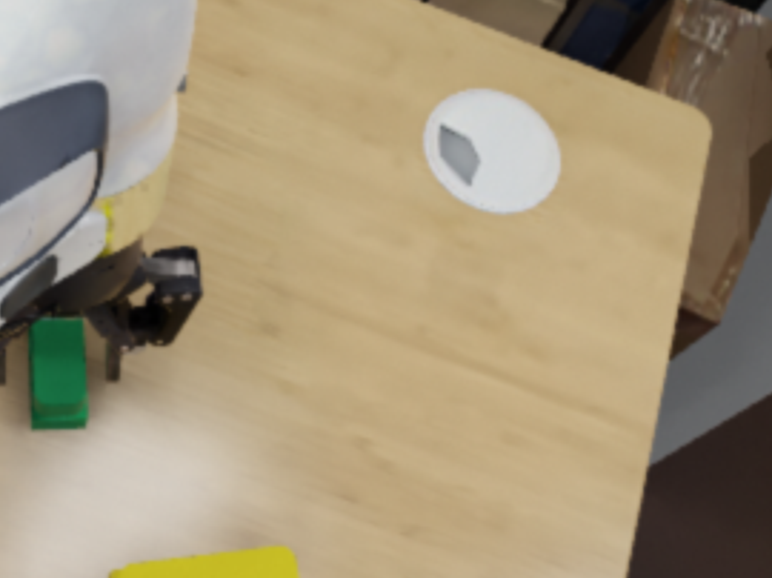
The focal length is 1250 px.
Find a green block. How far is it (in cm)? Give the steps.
Pixel: (67, 402)
Edge pixels: (29, 375), (85, 372)
Span in pixels = √((85 − 29)² + (375 − 372)²) = 56 px
True span ≈ 3.0 cm
Depth = focal length × true span / span in pixels = 1250 × 3.0 / 56 = 67.0 cm
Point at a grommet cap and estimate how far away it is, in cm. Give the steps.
Pixel: (527, 167)
Edge pixels: (428, 150), (557, 150)
Span in pixels = 557 − 428 = 129 px
True span ≈ 9.0 cm
Depth = focal length × true span / span in pixels = 1250 × 9.0 / 129 = 87.2 cm
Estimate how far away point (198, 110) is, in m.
0.809
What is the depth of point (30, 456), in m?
0.698
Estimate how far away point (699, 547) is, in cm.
158.4
